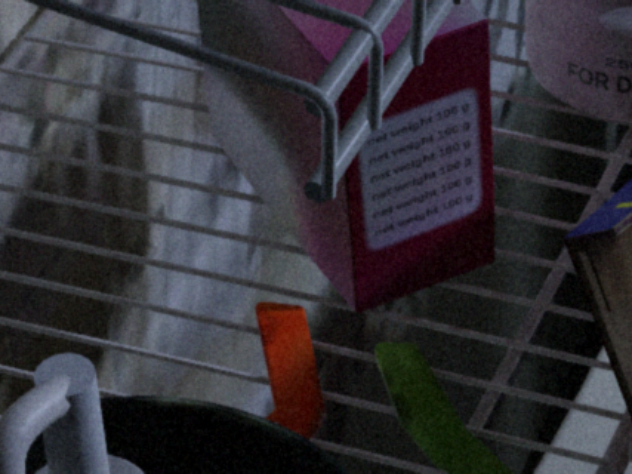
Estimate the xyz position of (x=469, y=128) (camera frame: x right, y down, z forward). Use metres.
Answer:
(0.061, -0.043, 0.921)

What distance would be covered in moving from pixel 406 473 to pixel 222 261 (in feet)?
1.96

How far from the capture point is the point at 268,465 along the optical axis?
0.85m

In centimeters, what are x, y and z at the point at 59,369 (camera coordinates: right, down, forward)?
(-5.8, 3.0, 52.6)

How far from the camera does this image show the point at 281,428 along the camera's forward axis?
33.19 inches

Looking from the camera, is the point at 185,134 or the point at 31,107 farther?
the point at 185,134

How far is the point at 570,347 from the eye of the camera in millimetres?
2544

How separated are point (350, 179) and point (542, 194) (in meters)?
1.35

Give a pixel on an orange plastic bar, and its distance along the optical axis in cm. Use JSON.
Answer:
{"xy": [308, 411], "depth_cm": 91.1}

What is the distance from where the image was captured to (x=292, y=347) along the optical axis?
3.065ft

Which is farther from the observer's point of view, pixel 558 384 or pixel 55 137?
pixel 558 384

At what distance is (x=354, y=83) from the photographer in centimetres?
87.7

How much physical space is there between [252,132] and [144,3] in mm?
284

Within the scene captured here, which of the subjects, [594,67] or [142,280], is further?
[142,280]

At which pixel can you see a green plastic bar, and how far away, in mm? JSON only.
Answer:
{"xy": [422, 408], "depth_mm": 909}

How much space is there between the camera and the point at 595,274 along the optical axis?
82.5 centimetres

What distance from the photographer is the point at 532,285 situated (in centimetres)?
229.4

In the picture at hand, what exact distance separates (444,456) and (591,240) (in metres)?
0.12

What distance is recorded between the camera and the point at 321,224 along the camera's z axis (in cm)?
94.9
